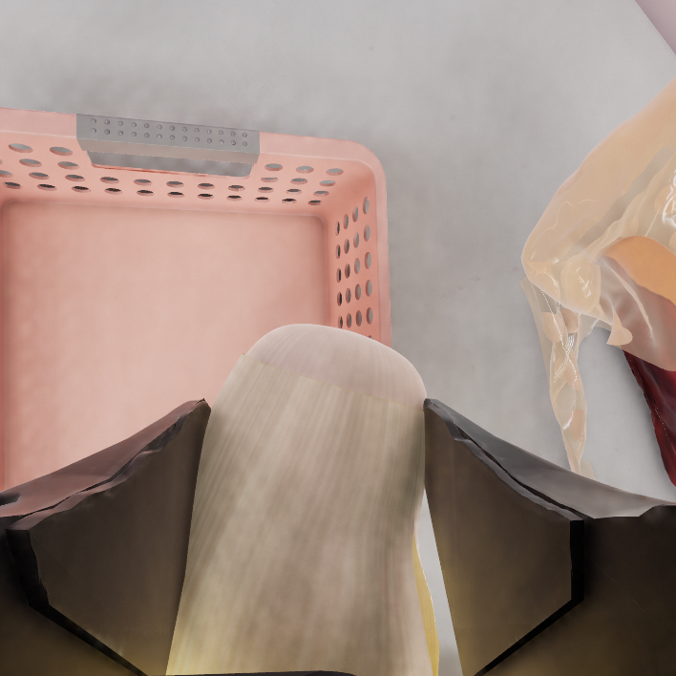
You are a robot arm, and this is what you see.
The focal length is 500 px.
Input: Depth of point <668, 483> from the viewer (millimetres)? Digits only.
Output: 415
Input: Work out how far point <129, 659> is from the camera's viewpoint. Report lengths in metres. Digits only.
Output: 0.089
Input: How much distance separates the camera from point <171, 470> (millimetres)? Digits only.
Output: 110
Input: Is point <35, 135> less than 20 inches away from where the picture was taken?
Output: yep
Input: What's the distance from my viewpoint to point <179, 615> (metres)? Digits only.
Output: 0.121
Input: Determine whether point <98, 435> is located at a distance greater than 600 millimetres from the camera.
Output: nope
